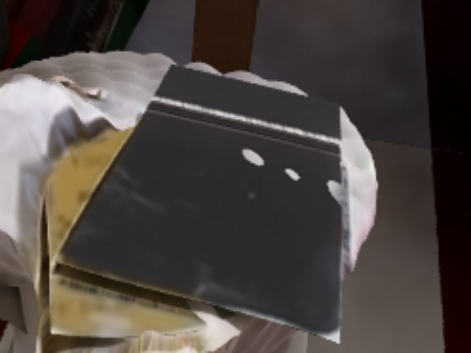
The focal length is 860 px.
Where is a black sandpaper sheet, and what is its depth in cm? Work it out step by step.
Pixel: (251, 247)
Opposite edges: (112, 159), (343, 225)
Apparent span = sqrt((343 - 112)**2 + (225 - 159)**2) = 240 px
Actual span ~ 11.7 cm
Distance from the camera = focal length * actual span / apparent span = 860 * 11.7 / 240 = 41.9 cm
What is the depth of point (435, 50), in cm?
99.9
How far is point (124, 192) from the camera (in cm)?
40.4
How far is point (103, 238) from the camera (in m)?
0.381
